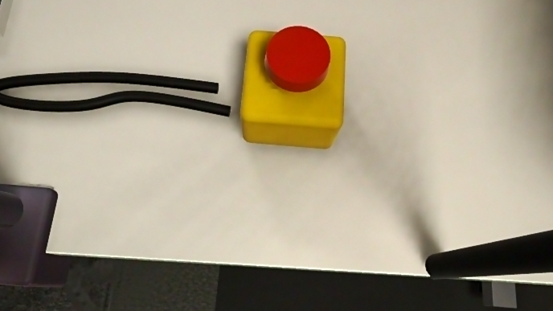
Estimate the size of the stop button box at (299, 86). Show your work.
Actual span ~ 6.9 cm
Edge pixels: (243, 81), (344, 90)
Span in the image = sqrt((344 - 243)**2 + (90 - 81)**2) = 101 px
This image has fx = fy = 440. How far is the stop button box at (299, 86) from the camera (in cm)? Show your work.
Depth = focal length * actual span / span in the image = 440 * 6.9 / 101 = 30.1 cm
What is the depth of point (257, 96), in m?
0.30
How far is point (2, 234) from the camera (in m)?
0.31
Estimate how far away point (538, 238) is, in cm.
19.3
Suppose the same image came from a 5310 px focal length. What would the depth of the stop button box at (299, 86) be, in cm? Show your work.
Depth = focal length * actual span / span in the image = 5310 * 6.9 / 101 = 362.8 cm
